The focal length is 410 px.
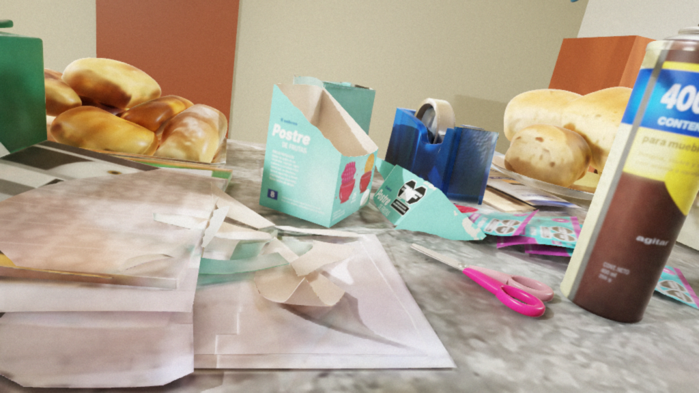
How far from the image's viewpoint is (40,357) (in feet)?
0.577

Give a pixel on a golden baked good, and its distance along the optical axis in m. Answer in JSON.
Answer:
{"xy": [121, 91], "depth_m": 0.505}

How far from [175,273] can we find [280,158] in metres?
0.192

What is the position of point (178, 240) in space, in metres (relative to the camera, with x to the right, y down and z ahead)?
(-0.112, 0.029, 0.269)

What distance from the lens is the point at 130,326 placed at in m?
0.203

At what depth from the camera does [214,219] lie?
12.40 inches

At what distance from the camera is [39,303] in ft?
0.634

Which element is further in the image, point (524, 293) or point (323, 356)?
point (524, 293)

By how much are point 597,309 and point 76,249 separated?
14.23 inches

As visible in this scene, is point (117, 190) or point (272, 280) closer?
point (272, 280)

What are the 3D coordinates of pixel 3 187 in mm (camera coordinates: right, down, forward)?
(-244, -6, 290)

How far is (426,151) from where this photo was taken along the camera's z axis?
595 mm

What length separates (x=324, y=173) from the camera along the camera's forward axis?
383 millimetres

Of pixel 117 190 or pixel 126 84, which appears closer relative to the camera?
pixel 117 190

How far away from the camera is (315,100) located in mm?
477

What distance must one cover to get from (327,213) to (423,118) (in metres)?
0.345

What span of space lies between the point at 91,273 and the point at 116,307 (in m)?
0.028

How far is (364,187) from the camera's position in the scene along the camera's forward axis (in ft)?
1.502
